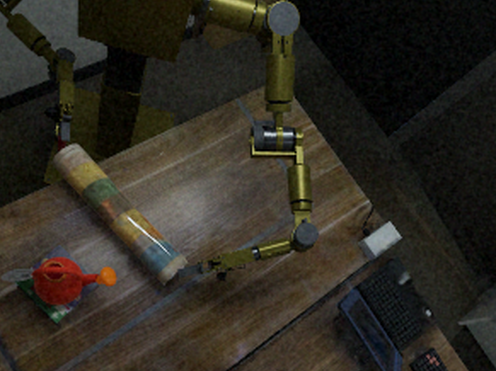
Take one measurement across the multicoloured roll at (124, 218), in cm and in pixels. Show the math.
Actual span ≈ 47.8 cm
Edge pixels: (61, 151), (176, 273)
Span in the image = sqrt((176 - 61)^2 + (273 - 151)^2) = 168 px
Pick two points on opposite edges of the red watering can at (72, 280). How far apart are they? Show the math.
Actual span ≈ 27.1 cm
Edge pixels: (3, 280), (115, 280)
Span in the image = 115 - 3 = 112 px
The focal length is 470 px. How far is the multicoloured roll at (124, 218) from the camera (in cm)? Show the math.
Distance = focal length * actual span / span in the image = 470 * 47.8 / 168 = 133.7 cm
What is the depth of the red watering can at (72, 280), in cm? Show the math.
Distance = focal length * actual span / span in the image = 470 * 27.1 / 112 = 113.7 cm
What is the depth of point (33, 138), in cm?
234.2
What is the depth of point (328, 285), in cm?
154.0
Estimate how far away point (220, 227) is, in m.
1.503
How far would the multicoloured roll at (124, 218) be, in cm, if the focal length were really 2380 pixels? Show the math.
Distance = focal length * actual span / span in the image = 2380 * 47.8 / 168 = 677.2 cm
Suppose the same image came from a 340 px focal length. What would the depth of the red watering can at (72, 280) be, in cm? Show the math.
Distance = focal length * actual span / span in the image = 340 * 27.1 / 112 = 82.3 cm
